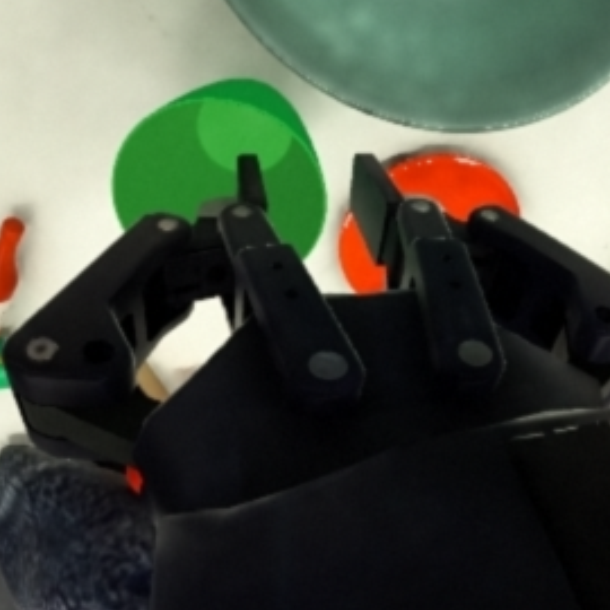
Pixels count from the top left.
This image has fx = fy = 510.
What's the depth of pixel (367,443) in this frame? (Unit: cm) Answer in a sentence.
The distance from the camera to pixel (367,443) is 7.7 cm.
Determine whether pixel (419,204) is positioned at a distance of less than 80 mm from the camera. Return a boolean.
False
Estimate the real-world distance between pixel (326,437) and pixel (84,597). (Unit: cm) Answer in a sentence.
In the real scene, pixel (326,437) and pixel (84,597) are separated by 32.9 cm, point to point.
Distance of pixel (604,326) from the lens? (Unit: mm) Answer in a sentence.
From the lens, pixel (604,326) is about 95 mm away.
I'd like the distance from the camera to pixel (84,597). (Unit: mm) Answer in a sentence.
In this image, the depth of pixel (84,597) is roughly 303 mm.
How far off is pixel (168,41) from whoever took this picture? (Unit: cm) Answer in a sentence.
Relative to the camera, pixel (168,41) sits at a depth of 20.8 cm.
